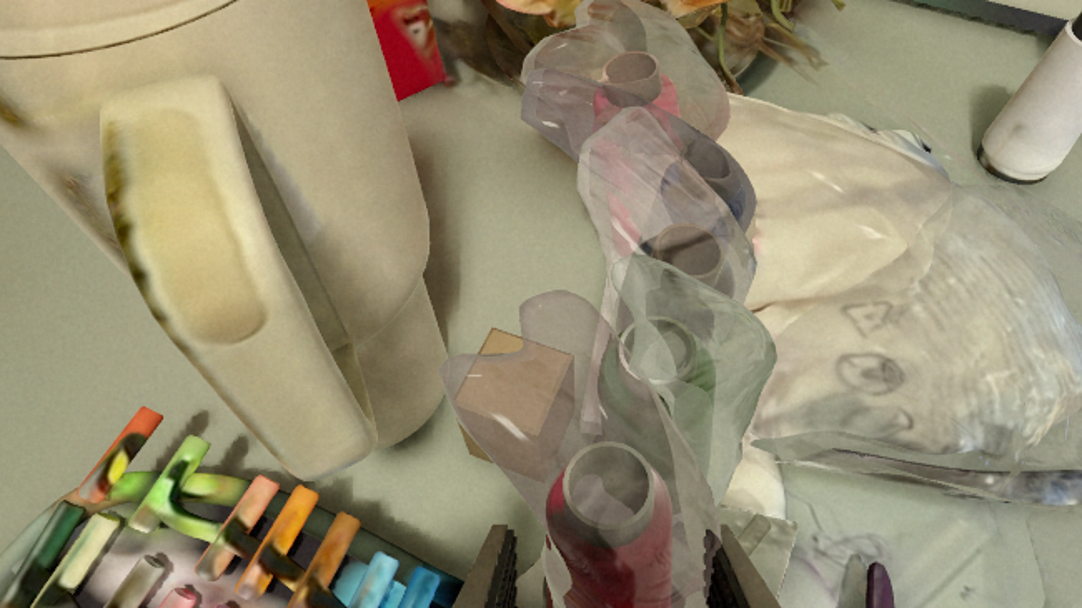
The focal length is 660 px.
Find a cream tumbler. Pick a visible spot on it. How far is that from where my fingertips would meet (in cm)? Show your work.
Where the fingertips would meet: at (609, 558), depth ≈ 19.5 cm
Cream tumbler: at (258, 165), depth ≈ 17.5 cm
Ahead = object depth - fingertip depth = 17.5 - 19.5 = -2.0 cm
Right of the fingertips ≈ -9.3 cm
Down from the fingertips ≈ -11.3 cm
Straight-line distance = √(ahead² + right² + down²) = √((-2.0)² + (-9.3)² + (-11.3)²) = 14.8 cm
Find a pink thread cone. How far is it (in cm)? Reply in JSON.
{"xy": [633, 57], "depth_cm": 29.7}
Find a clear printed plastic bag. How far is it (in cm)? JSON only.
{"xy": [1039, 395], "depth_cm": 33.0}
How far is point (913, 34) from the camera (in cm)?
57.1
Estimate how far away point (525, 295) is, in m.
0.405
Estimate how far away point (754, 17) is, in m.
0.566
